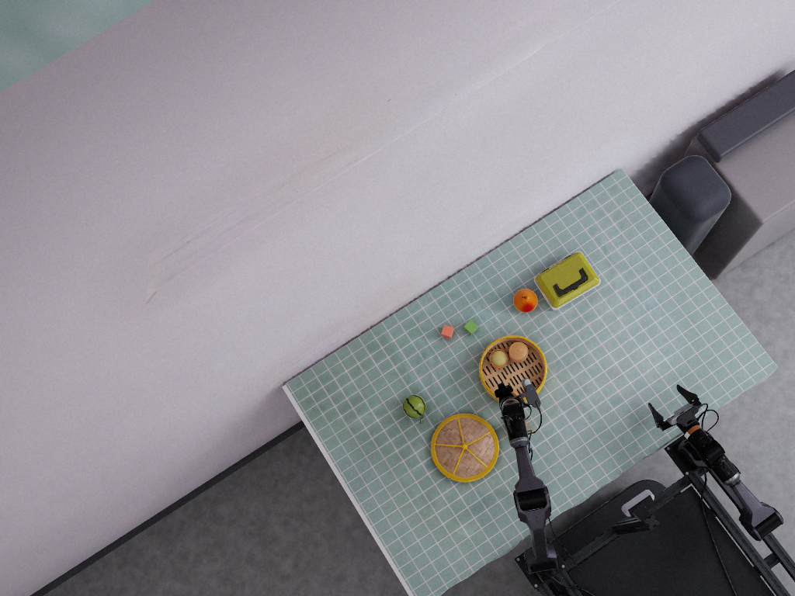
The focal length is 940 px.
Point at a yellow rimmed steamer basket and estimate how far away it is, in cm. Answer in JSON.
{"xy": [483, 375], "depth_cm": 306.9}
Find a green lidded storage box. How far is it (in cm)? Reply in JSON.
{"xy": [573, 277], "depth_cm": 306.6}
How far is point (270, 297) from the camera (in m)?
2.409
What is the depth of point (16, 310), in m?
1.724
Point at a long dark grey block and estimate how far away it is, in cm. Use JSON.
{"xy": [742, 119], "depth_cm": 324.2}
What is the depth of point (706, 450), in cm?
276.0
